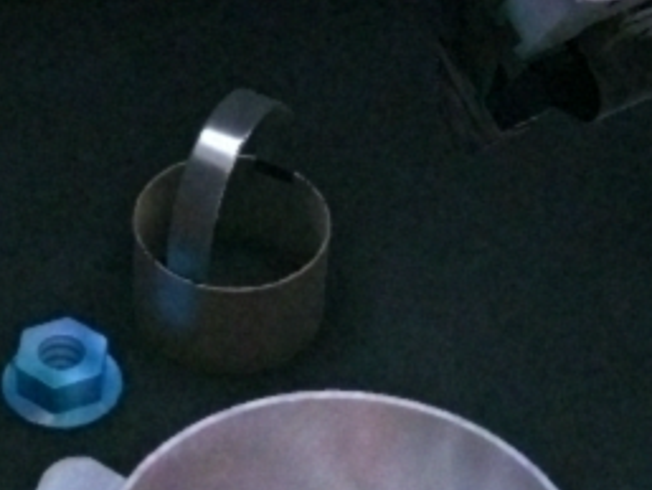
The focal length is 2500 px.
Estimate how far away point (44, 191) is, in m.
0.746
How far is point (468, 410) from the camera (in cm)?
69.6
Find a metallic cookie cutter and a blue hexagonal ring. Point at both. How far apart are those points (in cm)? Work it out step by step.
Metallic cookie cutter: pixel (277, 311), depth ≈ 68.5 cm
Blue hexagonal ring: pixel (34, 384), depth ≈ 67.8 cm
Difference in the image plane ≈ 6.9 cm
Depth difference = 68.5 - 67.8 = 0.7 cm
Distance = √(difference in the image plane² + depth difference²) = √(6.9² + 0.7²) = 6.9 cm
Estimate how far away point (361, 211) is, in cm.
74.8
